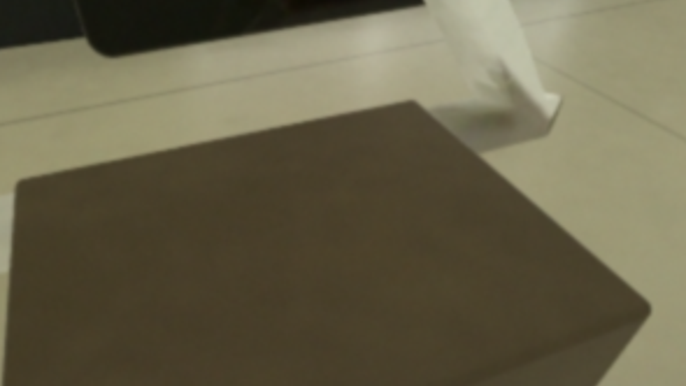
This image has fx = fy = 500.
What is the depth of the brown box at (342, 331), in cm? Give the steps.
Real size: about 19.1 cm
Edges: (4, 331), (636, 331)
Size in pixels = 636 - 4 = 632 px
Distance from the camera = focal length * real size / size in pixels = 500 * 19.1 / 632 = 15.1 cm
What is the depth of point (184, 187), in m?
0.199
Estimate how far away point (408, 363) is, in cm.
13.8
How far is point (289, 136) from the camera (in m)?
0.227
